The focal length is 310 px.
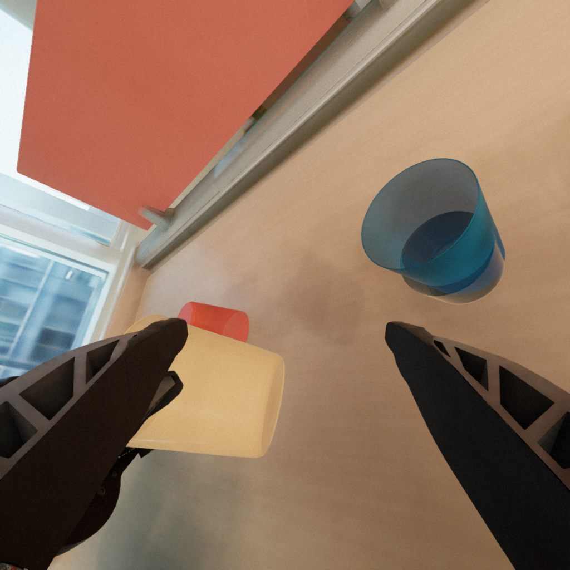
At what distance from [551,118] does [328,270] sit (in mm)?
226

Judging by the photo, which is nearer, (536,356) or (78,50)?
(536,356)

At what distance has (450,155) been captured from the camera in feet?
0.96

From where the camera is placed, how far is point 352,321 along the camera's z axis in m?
0.31

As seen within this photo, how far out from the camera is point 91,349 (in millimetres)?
87

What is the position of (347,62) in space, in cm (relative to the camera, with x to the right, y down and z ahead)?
(8.6, -30.5, 42.6)

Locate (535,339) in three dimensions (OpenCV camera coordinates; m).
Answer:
(0.158, 0.034, 0.196)

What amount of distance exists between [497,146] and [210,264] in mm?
512

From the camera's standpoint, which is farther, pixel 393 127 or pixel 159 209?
pixel 159 209

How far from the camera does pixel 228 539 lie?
1.098ft

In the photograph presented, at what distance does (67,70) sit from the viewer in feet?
1.63

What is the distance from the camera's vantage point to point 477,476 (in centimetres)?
6.8

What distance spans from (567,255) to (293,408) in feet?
0.86

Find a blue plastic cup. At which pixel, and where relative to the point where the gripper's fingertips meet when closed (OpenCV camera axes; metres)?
(422, 201), offset (0.106, -0.085, 0.112)

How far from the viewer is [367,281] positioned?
12.37 inches

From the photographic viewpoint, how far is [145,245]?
3.160ft

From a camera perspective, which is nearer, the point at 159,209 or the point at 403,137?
the point at 403,137

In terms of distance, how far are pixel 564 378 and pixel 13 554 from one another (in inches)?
9.55
